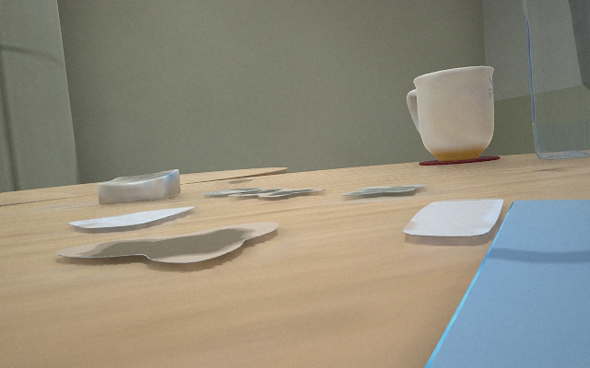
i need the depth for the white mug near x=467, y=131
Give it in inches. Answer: About 19.1in
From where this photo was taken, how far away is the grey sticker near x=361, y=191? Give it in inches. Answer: About 9.9in
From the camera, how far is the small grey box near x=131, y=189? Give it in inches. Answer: About 14.6in
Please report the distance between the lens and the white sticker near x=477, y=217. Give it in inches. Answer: About 5.3in
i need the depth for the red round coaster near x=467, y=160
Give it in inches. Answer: About 19.1in
